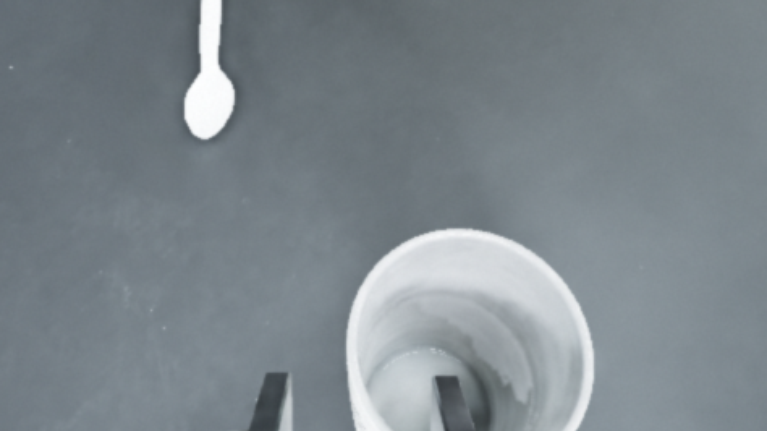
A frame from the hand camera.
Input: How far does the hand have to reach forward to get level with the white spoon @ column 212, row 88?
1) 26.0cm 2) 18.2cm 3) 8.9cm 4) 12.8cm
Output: 1
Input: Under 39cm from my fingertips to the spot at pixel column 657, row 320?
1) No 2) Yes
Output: 2
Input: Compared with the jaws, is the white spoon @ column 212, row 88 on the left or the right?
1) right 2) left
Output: 2
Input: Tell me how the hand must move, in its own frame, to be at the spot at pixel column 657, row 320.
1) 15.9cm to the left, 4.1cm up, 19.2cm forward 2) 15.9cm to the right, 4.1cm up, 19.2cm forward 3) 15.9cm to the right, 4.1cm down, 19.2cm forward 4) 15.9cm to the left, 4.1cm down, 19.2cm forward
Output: 3
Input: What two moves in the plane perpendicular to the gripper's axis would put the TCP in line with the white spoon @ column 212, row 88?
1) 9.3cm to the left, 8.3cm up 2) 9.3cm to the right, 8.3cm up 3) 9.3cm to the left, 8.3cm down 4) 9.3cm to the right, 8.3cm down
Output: 1
